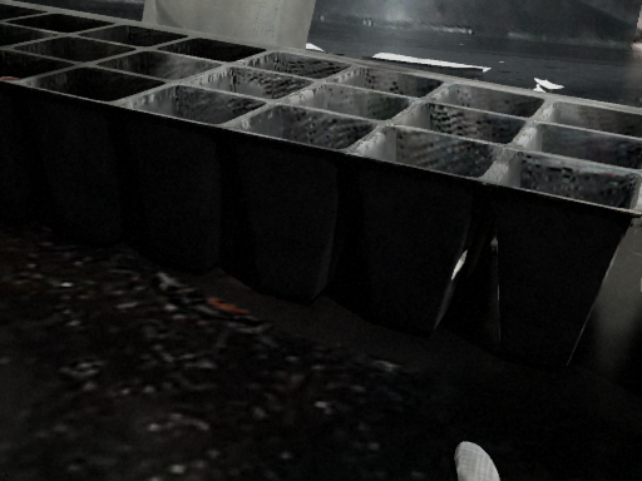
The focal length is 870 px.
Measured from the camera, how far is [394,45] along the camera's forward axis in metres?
0.494

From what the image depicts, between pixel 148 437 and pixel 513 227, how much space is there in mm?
76

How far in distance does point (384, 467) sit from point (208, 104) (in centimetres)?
10.1

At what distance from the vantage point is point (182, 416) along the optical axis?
0.153 m

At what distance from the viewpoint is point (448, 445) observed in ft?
0.495

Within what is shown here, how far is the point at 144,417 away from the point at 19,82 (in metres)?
0.091

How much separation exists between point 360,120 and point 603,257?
0.062 m

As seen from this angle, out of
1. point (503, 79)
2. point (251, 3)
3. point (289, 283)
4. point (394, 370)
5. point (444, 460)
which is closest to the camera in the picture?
point (444, 460)

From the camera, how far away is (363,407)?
0.523 ft

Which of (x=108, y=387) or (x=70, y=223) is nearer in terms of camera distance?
(x=108, y=387)

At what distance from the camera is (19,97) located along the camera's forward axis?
0.203 m

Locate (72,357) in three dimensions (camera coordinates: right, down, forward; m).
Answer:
(-0.048, 0.022, 0.167)

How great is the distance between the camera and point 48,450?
0.141 meters

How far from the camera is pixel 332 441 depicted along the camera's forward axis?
0.149 metres

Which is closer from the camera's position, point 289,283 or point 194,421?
point 194,421

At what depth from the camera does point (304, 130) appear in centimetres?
19.8

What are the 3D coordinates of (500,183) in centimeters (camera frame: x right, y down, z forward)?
(3.3, -1.0, 16.0)
